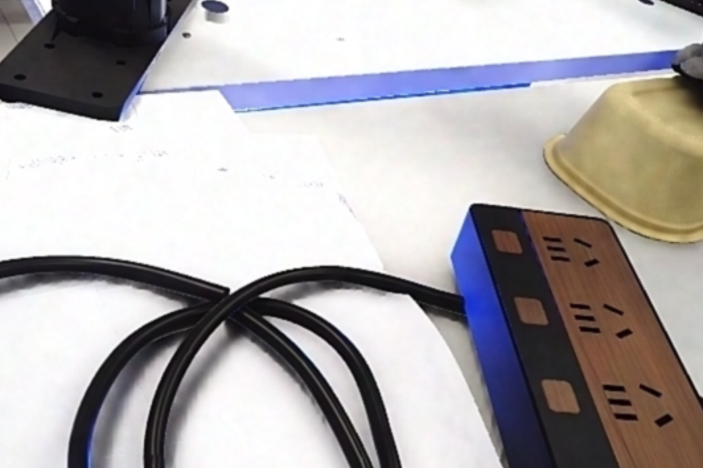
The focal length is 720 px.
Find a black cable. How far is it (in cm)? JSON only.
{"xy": [227, 306], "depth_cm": 27.3}
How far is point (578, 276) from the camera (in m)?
0.298
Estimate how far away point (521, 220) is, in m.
0.318
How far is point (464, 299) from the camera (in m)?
0.316
